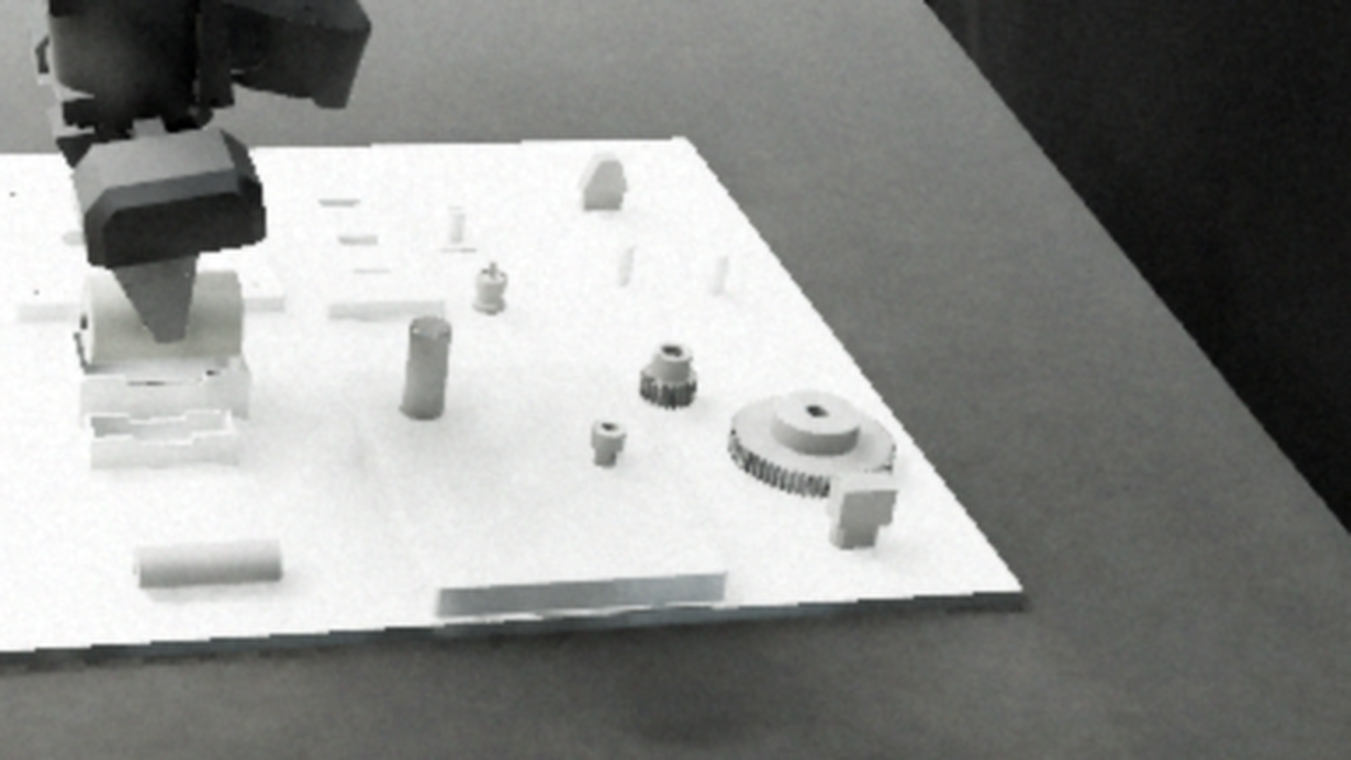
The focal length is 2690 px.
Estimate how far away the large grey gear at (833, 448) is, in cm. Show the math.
True size: about 6.1 cm
Endpoints: (731, 427), (891, 460)
Size in pixels = sqrt((891 - 731)^2 + (460 - 427)^2) = 163 px
Depth = focal length * true size / size in pixels = 2690 * 6.1 / 163 = 100.7 cm
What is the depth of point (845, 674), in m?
0.92
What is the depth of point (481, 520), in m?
0.95
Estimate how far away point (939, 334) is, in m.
1.14
